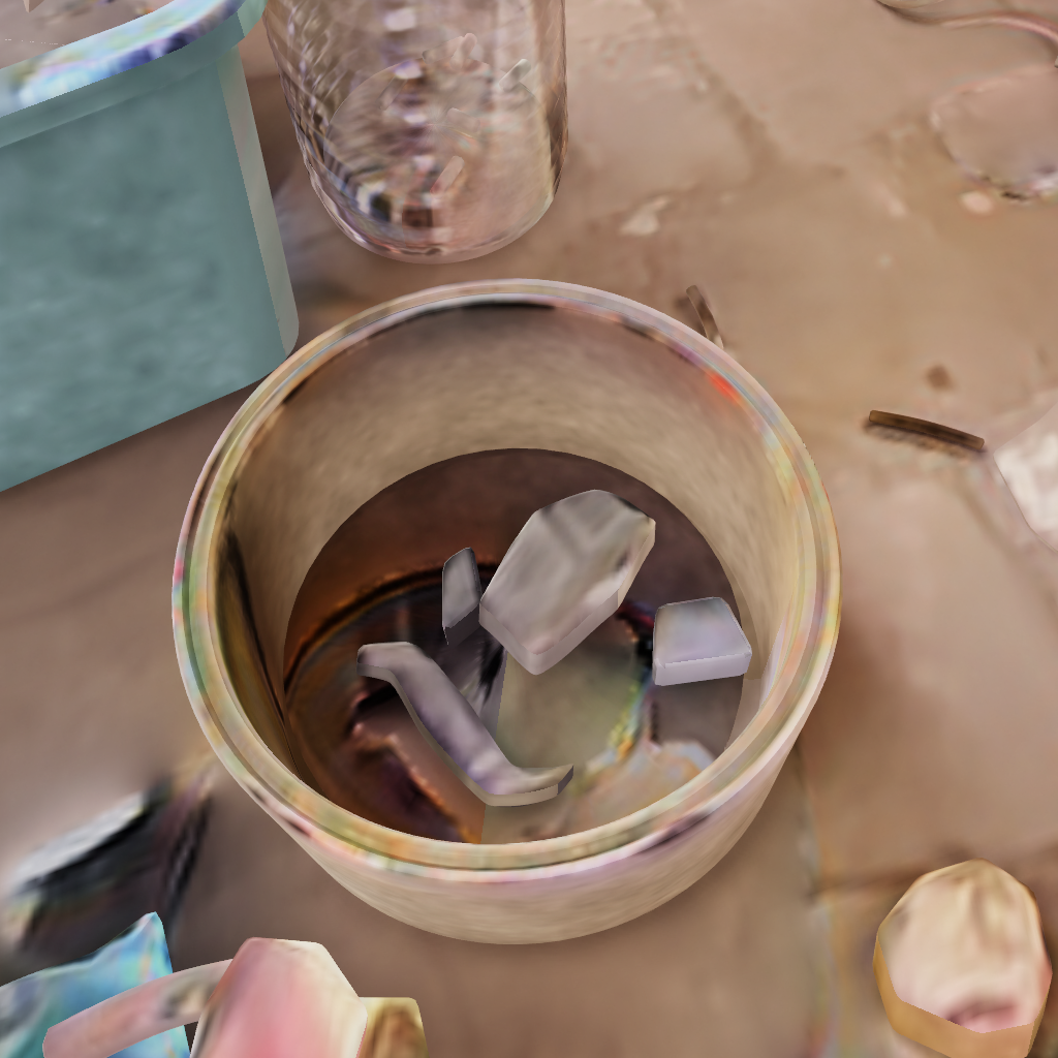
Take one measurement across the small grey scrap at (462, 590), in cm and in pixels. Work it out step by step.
True size: about 2.5 cm
Endpoints: (462, 549), (462, 641)
Size in the image = 641 - 549 = 92 px
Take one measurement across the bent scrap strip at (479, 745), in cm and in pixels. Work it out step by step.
True size: about 6.3 cm
Endpoints: (357, 652), (548, 798)
Size in the image = sqrt((548 - 357)^2 + (798 - 652)^2) = 240 px
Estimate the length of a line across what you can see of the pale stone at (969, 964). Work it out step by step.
True size: about 4.3 cm
Endpoints: (877, 985), (1047, 947)
Size in the image = sqrt((1047 - 877)^2 + (985 - 947)^2) = 174 px
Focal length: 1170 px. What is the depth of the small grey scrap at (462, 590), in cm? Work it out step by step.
Depth = focal length * true size / size in the image = 1170 * 2.5 / 92 = 31.8 cm
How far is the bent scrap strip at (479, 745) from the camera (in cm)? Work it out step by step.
Depth = focal length * true size / size in the image = 1170 * 6.3 / 240 = 30.7 cm
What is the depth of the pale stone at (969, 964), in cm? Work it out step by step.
Depth = focal length * true size / size in the image = 1170 * 4.3 / 174 = 28.9 cm
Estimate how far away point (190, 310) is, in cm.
35.3
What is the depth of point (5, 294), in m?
0.32
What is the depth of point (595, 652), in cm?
32.6
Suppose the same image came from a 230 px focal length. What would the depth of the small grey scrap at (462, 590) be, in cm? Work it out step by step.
Depth = focal length * true size / size in the image = 230 * 2.5 / 92 = 6.2 cm
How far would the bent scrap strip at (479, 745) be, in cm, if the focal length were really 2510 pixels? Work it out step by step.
Depth = focal length * true size / size in the image = 2510 * 6.3 / 240 = 65.9 cm
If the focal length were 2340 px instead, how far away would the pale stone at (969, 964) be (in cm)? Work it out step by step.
Depth = focal length * true size / size in the image = 2340 * 4.3 / 174 = 57.8 cm
